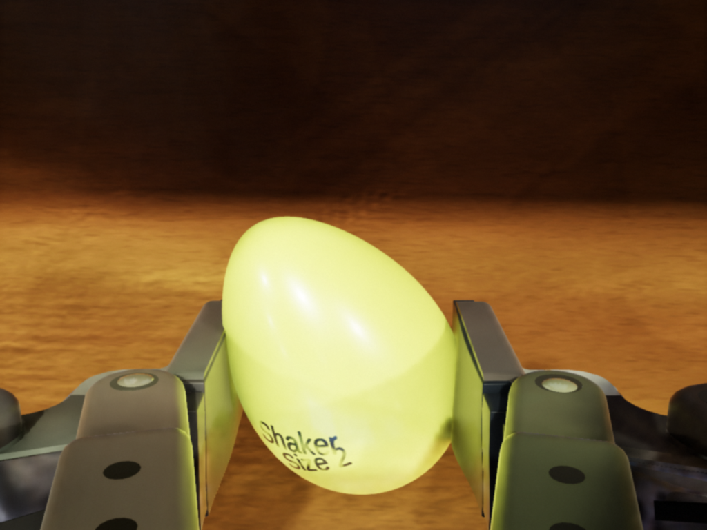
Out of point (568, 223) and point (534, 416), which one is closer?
point (534, 416)

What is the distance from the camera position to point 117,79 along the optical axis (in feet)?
0.731

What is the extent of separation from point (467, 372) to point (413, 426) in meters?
0.013

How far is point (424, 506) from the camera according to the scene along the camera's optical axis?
6.71 inches

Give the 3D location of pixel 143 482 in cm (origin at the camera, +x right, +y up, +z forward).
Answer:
(-1.7, -1.8, 6.4)

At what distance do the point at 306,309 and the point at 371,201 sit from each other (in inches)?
3.85

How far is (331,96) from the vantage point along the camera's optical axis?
0.725 feet

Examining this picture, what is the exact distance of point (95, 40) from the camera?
229 mm

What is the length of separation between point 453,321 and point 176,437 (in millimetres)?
75

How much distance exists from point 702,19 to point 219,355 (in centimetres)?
19.8

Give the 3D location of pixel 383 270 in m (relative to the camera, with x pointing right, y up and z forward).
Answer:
(0.005, -0.001, 0.119)

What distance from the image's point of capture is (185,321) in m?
0.189

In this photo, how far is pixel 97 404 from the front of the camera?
0.289 ft

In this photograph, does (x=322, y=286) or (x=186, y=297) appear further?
(x=186, y=297)

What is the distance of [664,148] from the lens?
21.4cm

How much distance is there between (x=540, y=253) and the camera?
19.9cm

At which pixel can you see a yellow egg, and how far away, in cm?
[305,310], 11.1 cm

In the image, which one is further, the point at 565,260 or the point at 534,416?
the point at 565,260
